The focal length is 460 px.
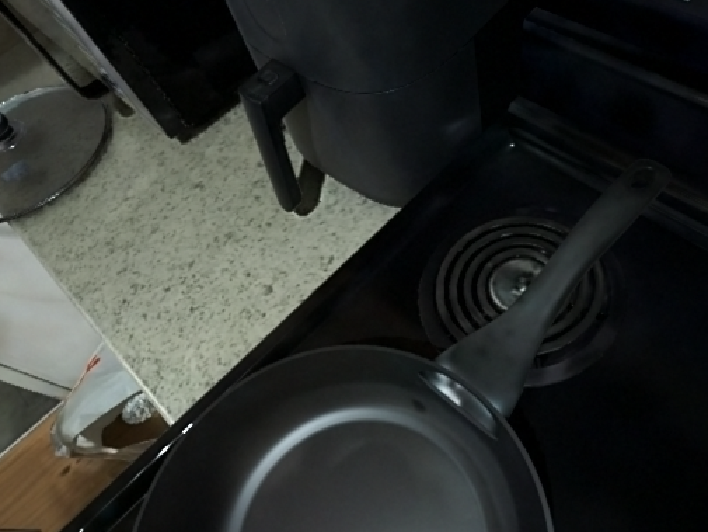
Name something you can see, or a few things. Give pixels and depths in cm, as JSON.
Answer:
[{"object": "air fryer", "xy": [396, 127], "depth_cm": 43.7}, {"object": "pan", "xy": [415, 515], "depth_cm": 29.8}]

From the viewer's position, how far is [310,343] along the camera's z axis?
1.376 feet

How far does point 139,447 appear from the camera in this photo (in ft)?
4.087

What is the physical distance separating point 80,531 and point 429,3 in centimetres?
48.2

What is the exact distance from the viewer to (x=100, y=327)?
22.39 inches

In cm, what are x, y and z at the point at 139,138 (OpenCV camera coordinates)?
(-28.1, -16.0, 74.5)

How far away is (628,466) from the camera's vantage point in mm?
283

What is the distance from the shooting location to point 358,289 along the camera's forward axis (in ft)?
1.430

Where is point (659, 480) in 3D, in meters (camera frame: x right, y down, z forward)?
(0.221, 0.155, 0.272)

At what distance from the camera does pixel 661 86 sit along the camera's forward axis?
0.350m

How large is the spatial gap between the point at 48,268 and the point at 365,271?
1.431 ft

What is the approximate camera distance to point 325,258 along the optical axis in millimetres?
532

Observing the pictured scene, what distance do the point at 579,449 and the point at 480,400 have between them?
106 millimetres

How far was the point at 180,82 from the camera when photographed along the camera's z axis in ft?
2.138
